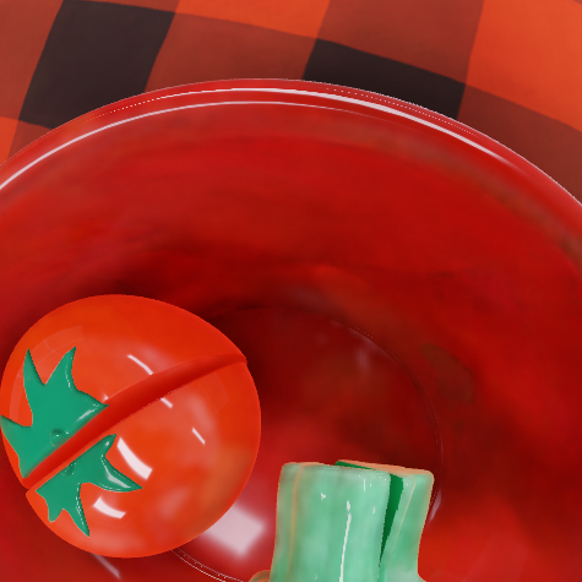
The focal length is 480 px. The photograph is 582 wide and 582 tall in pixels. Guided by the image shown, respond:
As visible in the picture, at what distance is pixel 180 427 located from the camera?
0.08 m

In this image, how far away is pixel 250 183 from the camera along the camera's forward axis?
8.4 centimetres

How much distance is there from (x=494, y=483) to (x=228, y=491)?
6.8cm

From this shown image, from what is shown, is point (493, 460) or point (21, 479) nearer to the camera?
point (21, 479)

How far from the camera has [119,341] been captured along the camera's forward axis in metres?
0.08

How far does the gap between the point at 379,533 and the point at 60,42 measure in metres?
0.15

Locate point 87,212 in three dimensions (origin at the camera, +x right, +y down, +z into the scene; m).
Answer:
(-0.037, -0.014, 0.081)

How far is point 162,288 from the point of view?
0.364 feet

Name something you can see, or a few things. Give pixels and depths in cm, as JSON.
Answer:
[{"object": "red tomato", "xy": [90, 417], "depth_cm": 7.3}]

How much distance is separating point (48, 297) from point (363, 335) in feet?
0.24

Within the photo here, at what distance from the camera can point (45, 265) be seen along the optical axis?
88mm

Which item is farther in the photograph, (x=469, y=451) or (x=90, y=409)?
(x=469, y=451)

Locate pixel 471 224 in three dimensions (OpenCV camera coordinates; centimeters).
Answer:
(2.9, -1.1, 7.4)

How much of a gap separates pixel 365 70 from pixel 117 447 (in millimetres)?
101

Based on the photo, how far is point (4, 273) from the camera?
8.0cm

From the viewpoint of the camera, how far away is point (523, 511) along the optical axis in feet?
0.33

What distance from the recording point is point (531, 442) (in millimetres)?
97
